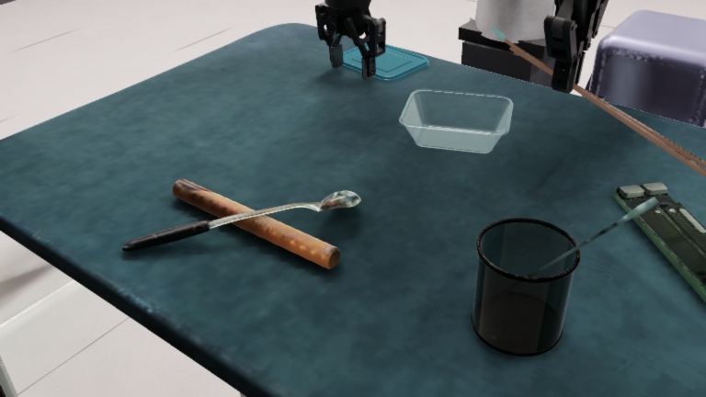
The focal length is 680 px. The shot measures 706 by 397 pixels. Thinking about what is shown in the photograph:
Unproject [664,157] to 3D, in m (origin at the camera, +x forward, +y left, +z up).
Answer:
(0.900, -0.410, 0.054)

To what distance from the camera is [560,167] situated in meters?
0.886

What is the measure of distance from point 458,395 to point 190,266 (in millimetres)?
320

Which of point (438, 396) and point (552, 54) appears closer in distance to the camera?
point (438, 396)

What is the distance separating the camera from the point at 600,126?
0.976 m

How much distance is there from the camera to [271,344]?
64.0 cm

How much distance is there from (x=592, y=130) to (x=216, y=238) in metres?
0.548

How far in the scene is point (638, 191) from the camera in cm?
81.1

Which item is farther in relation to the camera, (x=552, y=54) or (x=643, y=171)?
(x=643, y=171)

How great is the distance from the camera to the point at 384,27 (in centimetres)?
105.5

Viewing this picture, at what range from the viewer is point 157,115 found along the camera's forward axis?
1.042 m

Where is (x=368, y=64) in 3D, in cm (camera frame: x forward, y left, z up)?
(109.8, -2.4, 21.5)

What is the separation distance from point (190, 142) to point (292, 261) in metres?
0.316

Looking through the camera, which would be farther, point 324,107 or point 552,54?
point 324,107

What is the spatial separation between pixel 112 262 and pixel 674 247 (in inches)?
23.69

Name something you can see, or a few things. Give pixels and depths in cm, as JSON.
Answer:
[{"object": "clear plastic container", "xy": [492, 114], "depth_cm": 96.4}, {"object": "wooden rolling pin", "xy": [269, 229], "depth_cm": 75.4}, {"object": "brown sticks", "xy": [660, 140], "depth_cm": 67.2}, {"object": "long thin utensil", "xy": [652, 200], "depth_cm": 54.1}, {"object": "silver utensil", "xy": [334, 200], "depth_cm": 77.3}]

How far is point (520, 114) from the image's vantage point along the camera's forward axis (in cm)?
101.3

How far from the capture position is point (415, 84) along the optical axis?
1112 mm
